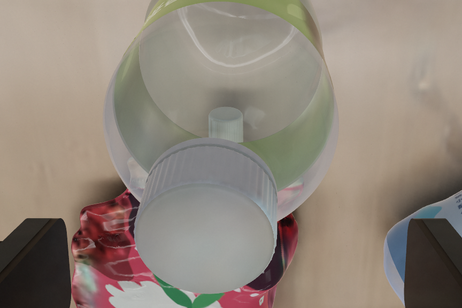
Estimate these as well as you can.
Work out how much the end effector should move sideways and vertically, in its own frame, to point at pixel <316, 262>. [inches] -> You'd move 1.4 in right and 3.3 in down.
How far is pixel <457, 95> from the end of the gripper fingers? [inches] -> My estimate: 7.2 in.
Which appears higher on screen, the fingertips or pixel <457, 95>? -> Pixel <457, 95> is higher in the shot.
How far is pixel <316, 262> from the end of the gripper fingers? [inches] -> My estimate: 8.1 in.
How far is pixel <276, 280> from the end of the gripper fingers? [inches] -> My estimate: 6.6 in.
